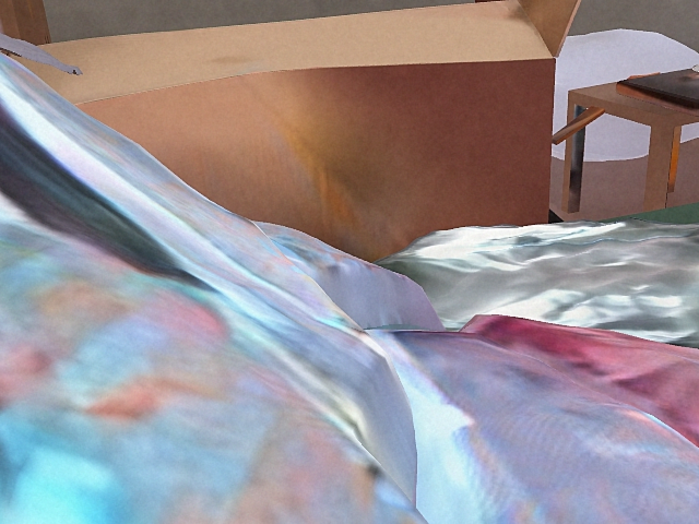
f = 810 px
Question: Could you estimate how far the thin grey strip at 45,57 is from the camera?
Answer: 51.8 centimetres

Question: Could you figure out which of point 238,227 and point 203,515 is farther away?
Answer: point 238,227

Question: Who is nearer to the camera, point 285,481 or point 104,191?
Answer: point 285,481

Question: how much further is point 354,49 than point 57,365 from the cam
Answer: 54.8 centimetres

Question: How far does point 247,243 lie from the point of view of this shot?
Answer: 42.7 centimetres

